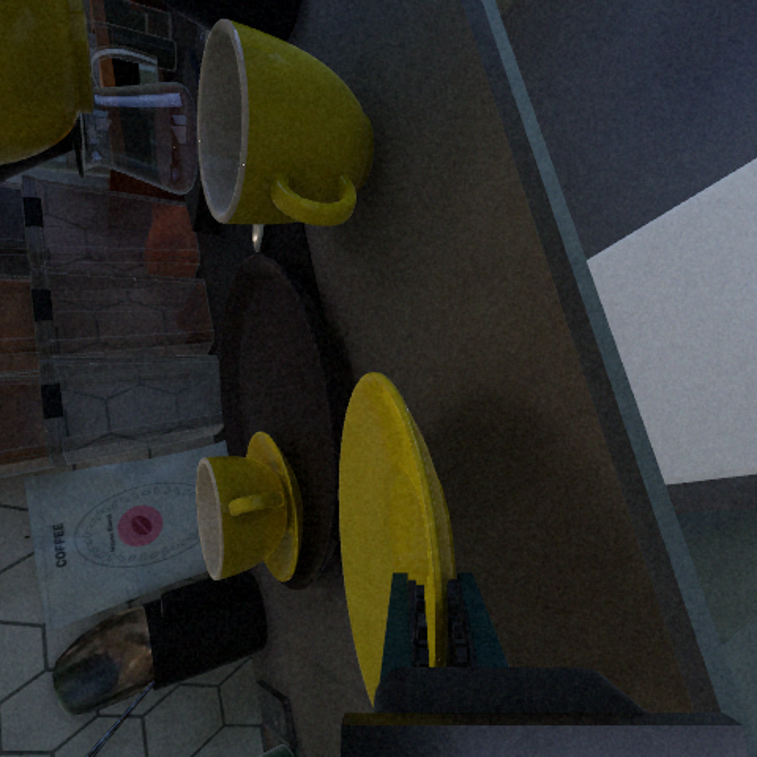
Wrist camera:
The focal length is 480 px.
To center on the yellow cup located at (249, 522), the arm must translate left.
The z-distance from the camera to the yellow cup located at (249, 522) is fourteen inches.
